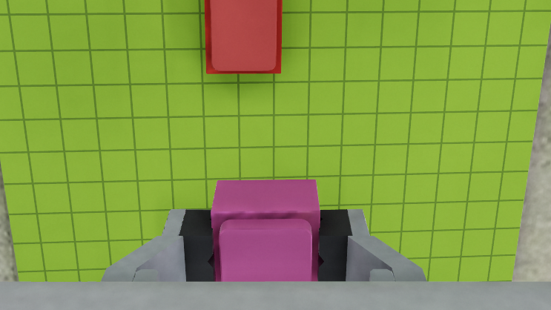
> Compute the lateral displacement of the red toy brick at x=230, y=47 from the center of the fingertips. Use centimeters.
1.6cm left
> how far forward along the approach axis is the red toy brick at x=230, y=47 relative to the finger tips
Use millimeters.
69mm
